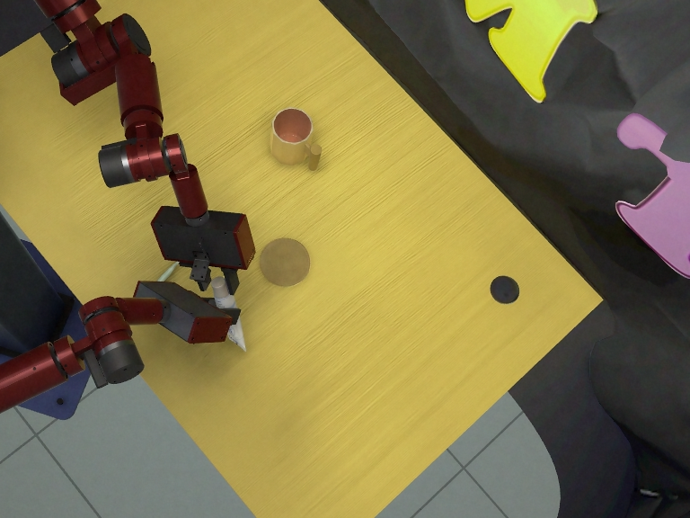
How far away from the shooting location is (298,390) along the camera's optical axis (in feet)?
5.23

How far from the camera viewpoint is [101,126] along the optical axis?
1.72 meters

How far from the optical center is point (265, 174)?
1725 mm

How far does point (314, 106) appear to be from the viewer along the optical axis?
1787 mm

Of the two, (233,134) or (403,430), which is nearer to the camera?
(403,430)

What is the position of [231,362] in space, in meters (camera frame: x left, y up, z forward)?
(0.211, -0.193, 1.595)

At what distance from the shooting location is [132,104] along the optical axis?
50.49 inches

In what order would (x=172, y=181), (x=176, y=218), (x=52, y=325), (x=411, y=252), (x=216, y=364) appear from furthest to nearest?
(x=52, y=325)
(x=411, y=252)
(x=216, y=364)
(x=176, y=218)
(x=172, y=181)

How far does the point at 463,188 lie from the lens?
176.8 cm

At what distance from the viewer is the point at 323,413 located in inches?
62.44

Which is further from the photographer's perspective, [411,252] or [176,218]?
[411,252]

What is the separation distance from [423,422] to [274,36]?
0.86m

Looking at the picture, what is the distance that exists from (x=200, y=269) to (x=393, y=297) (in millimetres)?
442

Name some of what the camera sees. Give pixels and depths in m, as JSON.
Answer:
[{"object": "round brown coaster", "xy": [284, 263], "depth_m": 1.667}, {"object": "beige cup", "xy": [287, 123], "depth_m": 1.717}]

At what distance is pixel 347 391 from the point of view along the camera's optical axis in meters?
1.60

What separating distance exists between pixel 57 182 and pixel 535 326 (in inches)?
38.44

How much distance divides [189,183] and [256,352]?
44.0 centimetres

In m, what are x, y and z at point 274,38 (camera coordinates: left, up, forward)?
(0.150, 0.470, 1.827)
